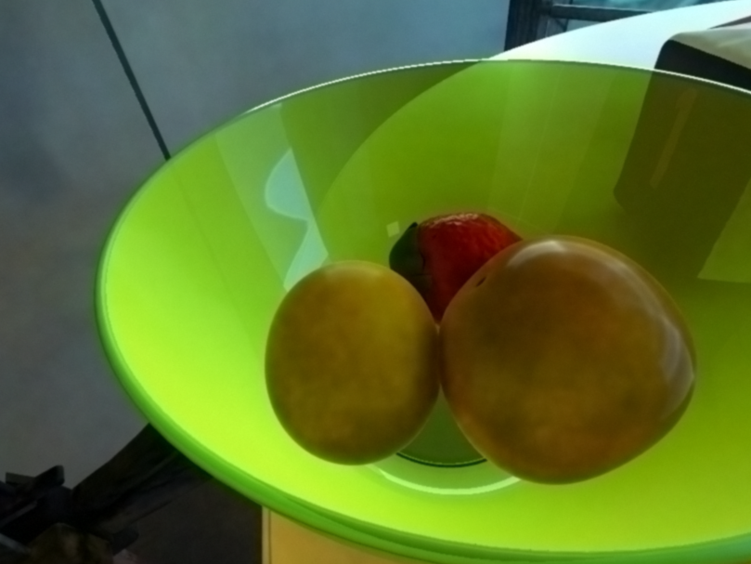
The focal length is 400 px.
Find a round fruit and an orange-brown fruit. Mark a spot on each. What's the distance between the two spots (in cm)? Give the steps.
Round fruit: pixel (347, 369), depth ~ 9.4 cm
Orange-brown fruit: pixel (562, 333), depth ~ 8.3 cm
Gap in the image plane ~ 4.5 cm
Depth gap = 9.4 - 8.3 = 1.1 cm
Total distance = sqrt(gap in the image plane**2 + depth gap**2) = sqrt(4.5**2 + 1.1**2) = 4.6 cm
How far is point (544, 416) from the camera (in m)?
0.084
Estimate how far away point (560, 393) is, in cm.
8.2
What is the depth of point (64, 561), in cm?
20.1
